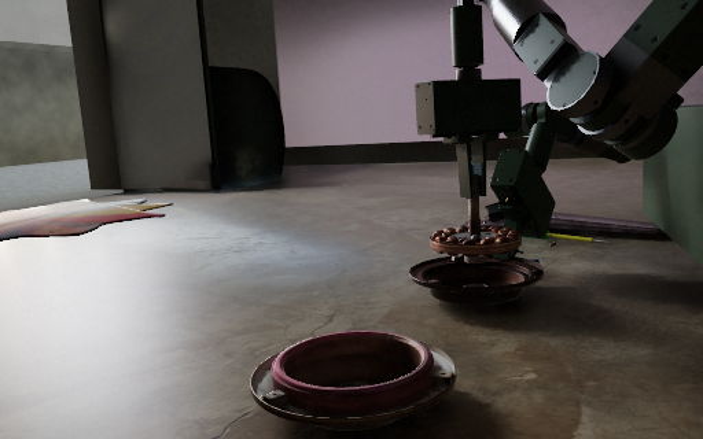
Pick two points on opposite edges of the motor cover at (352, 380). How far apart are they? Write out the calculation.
True span ≈ 19.5 cm
Opposite edges: (249, 380), (455, 380)
Apparent span = 455 - 249 = 206 px
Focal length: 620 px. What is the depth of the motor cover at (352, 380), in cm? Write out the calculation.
Depth = focal length * true span / apparent span = 620 * 19.5 / 206 = 58.7 cm
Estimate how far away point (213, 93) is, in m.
2.645
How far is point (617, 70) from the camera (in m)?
0.576
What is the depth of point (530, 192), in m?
0.989
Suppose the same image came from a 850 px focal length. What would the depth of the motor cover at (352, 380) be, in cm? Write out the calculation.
Depth = focal length * true span / apparent span = 850 * 19.5 / 206 = 80.5 cm
